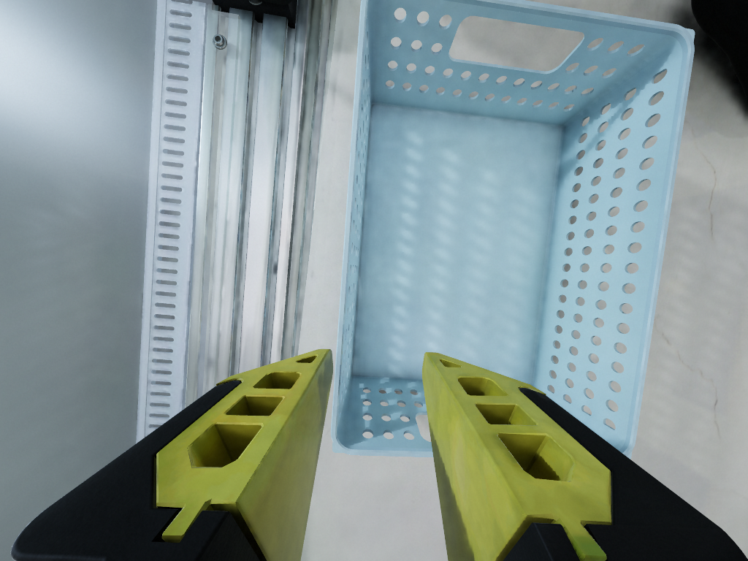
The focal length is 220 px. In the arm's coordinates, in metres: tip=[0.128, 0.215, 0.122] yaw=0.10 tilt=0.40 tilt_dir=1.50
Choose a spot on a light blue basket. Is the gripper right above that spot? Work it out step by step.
Light blue basket: pixel (495, 189)
Going straight down, the gripper lands at: (368, 305)
Offset right in the image ≈ 0.127 m
Offset up in the image ≈ 0.119 m
Image right, in the arm's axes = (cos(yaw), sin(yaw)) = (cos(0.10), sin(0.10)) = (0.995, 0.100)
Image up, in the arm's axes = (-sin(yaw), cos(yaw)) = (-0.100, 0.995)
Move = offset right · image right + offset up · image up = 0.127 · (0.995, 0.100) + 0.119 · (-0.100, 0.995) = (0.114, 0.131) m
Target = tip + move = (0.128, 0.215) + (0.114, 0.131) = (0.242, 0.346) m
Distance to move = √(0.114² + 0.131²) = 0.174 m
Lined up (within 0.02 m)? 0.174 ≥ 0.02, so no
